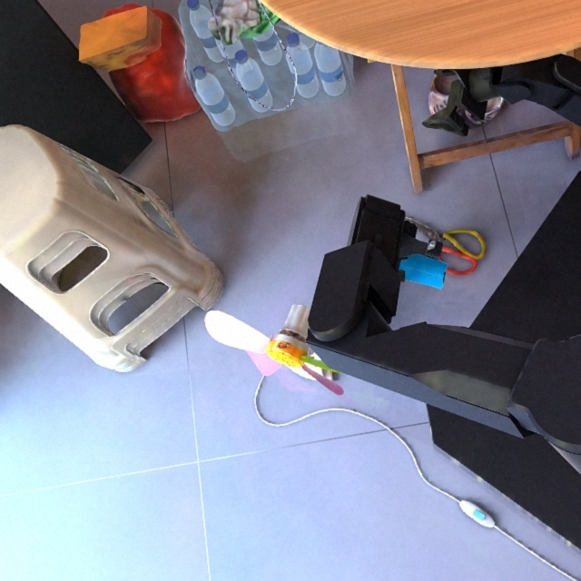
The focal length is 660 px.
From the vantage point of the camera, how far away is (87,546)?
1.415 meters

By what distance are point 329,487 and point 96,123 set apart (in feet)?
3.093

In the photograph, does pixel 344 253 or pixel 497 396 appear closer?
pixel 497 396

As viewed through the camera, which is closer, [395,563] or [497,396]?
[497,396]

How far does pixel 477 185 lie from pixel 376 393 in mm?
512

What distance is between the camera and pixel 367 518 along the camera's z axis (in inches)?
51.70

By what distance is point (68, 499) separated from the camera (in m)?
1.453

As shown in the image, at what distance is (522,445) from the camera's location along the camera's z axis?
3.478 ft

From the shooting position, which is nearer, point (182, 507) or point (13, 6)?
point (13, 6)

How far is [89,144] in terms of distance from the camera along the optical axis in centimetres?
150.3

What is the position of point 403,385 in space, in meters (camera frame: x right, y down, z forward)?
(0.137, 0.115, 0.795)

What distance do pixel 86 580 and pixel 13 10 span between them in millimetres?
1137

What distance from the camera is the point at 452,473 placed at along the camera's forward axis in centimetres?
130.3

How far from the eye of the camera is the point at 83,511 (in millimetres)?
1438

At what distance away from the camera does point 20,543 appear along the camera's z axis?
1449mm

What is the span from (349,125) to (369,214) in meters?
0.586

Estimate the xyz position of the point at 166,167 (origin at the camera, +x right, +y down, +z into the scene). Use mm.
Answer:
(-309, -306, 1634)
